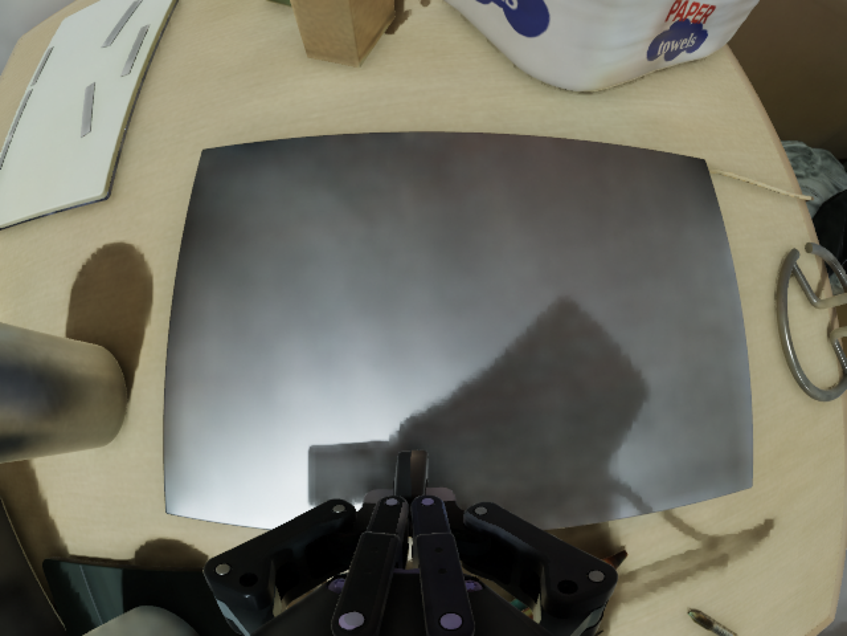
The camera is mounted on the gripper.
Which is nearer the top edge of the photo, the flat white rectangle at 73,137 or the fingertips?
The flat white rectangle at 73,137.
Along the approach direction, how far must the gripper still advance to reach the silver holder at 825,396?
3.3 cm.
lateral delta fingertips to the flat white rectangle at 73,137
30.0 cm to the left.
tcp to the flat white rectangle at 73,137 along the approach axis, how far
10.7 cm.
